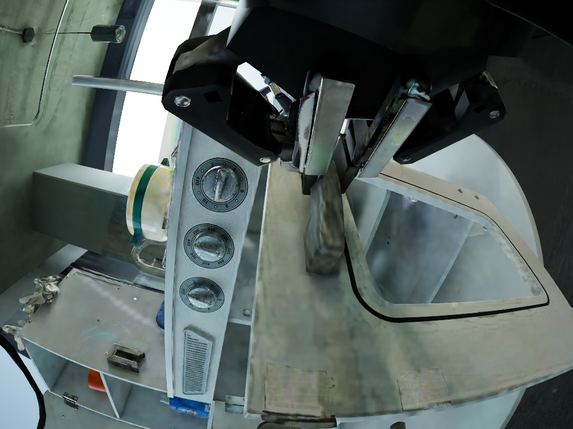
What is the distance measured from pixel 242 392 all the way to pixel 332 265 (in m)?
0.52

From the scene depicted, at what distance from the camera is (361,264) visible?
14.2cm

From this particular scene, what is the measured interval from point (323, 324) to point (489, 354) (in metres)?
0.09

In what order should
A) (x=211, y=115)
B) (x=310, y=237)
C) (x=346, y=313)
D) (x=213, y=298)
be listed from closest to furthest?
1. (x=211, y=115)
2. (x=346, y=313)
3. (x=310, y=237)
4. (x=213, y=298)

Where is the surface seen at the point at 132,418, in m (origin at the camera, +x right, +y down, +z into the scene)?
(-0.404, 0.535, 0.532)

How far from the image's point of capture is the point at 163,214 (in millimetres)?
376

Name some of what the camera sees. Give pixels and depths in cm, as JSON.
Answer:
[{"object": "cloth", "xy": [38, 297], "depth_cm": 46.7}]

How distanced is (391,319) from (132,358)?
0.58m

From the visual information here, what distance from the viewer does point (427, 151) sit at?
0.387ft

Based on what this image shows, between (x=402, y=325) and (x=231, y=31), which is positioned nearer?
(x=231, y=31)

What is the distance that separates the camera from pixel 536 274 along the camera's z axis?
190 mm

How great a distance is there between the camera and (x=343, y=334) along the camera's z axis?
0.10 meters

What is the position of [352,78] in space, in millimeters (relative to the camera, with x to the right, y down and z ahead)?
(20, -41, 78)

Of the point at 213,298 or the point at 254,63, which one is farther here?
the point at 213,298

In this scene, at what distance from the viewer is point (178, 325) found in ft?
1.19

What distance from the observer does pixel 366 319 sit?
0.11m

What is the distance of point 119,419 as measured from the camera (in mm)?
512
